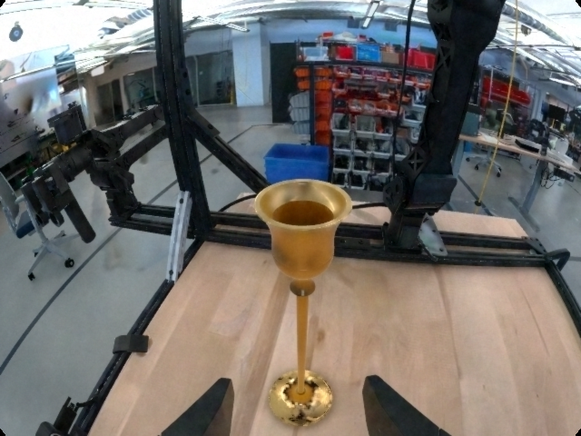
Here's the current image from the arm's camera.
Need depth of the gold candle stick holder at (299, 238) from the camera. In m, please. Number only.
0.074

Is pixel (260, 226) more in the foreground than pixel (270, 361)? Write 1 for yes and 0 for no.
0

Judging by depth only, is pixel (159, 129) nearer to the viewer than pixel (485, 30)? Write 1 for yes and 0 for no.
0

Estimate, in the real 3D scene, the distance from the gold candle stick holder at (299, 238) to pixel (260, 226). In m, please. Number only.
0.401

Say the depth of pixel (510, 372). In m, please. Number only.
0.186

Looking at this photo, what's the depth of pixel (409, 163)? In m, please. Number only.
0.305

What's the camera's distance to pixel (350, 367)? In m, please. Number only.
0.244

